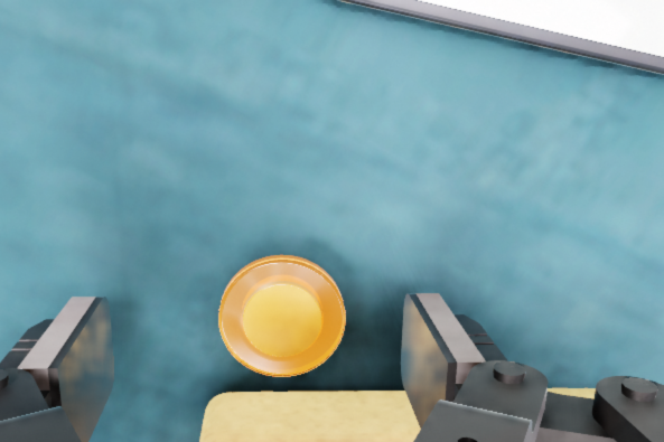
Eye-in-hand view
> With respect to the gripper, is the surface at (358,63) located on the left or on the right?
right
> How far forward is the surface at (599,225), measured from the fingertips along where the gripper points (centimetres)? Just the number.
1.1
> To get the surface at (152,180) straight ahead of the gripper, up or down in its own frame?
up
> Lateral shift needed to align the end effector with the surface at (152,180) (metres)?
0.023 to the left
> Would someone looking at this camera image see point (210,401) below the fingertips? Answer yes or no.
yes
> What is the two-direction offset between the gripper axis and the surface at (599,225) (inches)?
3.1 to the right; 0.8 up
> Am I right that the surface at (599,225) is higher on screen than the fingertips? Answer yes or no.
yes
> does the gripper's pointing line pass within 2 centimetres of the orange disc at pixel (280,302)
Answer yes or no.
yes
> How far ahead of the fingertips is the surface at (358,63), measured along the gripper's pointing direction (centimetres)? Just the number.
1.2
